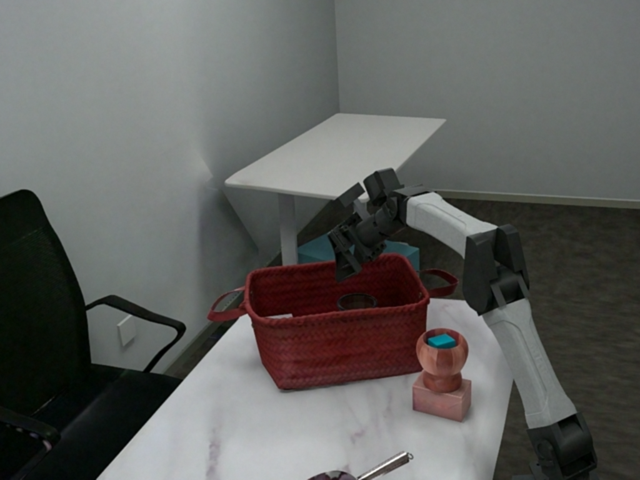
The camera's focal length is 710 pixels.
Give me the range from the camera to the light pink box at 446,403. No need to be exact. Tell me briefly.

I'd say 1.3 meters.

Does the red woven basket at 388,336 sit beyond the 1 meter mark from the camera?

yep

Is the reddish-pink cup at 437,365 nearer the camera than the spot at 55,197, or is it the reverse? Tell me briefly.

That's the reddish-pink cup at 437,365.

Which is closer to where the photo was taken from, the spot at 8,239 or the spot at 127,458? Tell me briefly.

The spot at 127,458 is nearer the lens.

